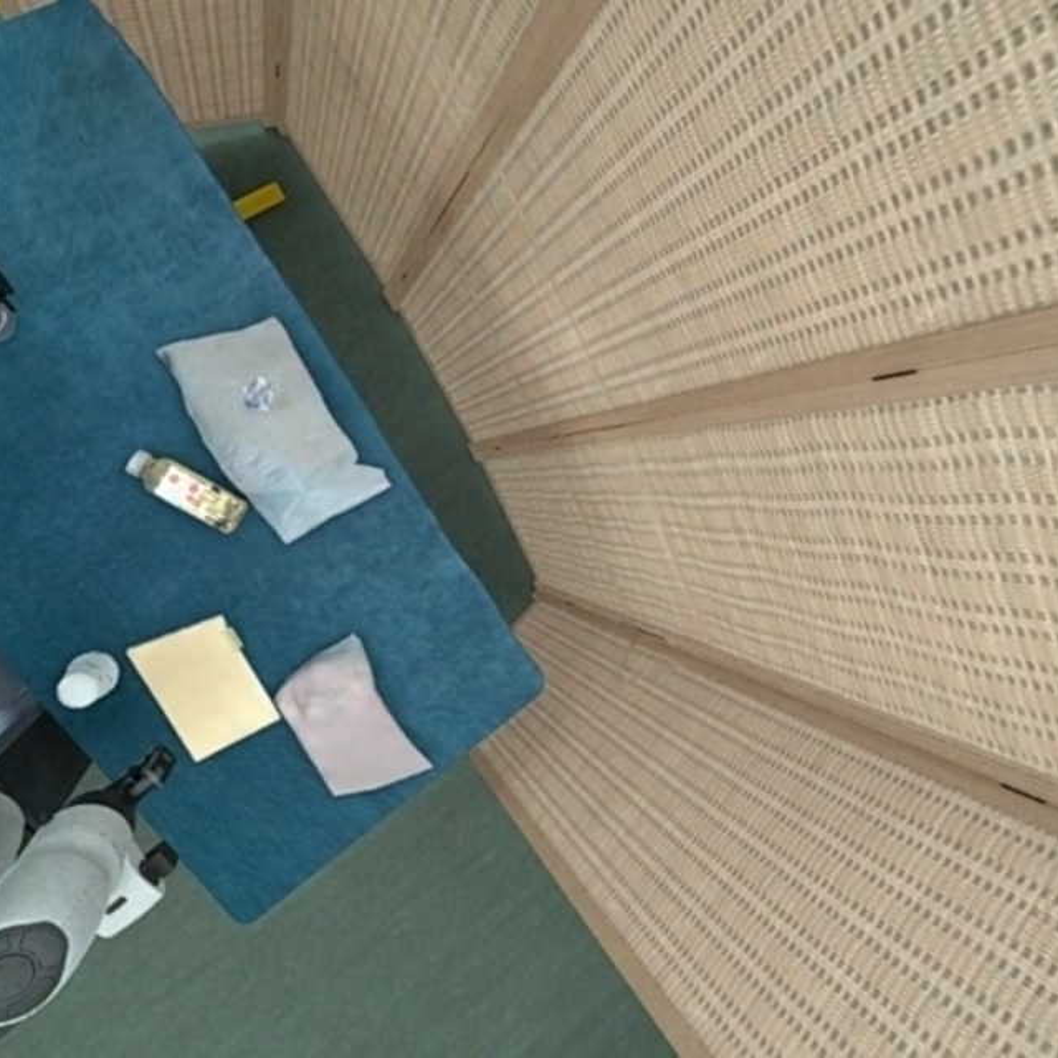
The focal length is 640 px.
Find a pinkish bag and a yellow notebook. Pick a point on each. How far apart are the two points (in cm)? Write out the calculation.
Pinkish bag: at (344, 716), depth ~ 112.7 cm
Yellow notebook: at (233, 703), depth ~ 110.7 cm
Difference in the image plane ~ 18.9 cm
Depth difference = 112.7 - 110.7 = 2.0 cm
Total distance = sqrt(difference in the image plane**2 + depth difference**2) = sqrt(18.9**2 + 2.0**2) = 19.0 cm
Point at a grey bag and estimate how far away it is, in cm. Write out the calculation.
Location: (255, 435)
Edge pixels: (208, 335), (333, 514)
Apparent size = sqrt((333 - 208)**2 + (514 - 335)**2) = 218 px
True size ~ 35.3 cm
Depth = focal length * true size / apparent size = 640 * 35.3 / 218 = 103.6 cm
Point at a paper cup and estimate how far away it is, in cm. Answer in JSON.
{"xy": [83, 685], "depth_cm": 96.2}
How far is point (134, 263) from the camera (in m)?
1.02
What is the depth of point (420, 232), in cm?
141.5
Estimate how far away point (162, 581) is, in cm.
106.6
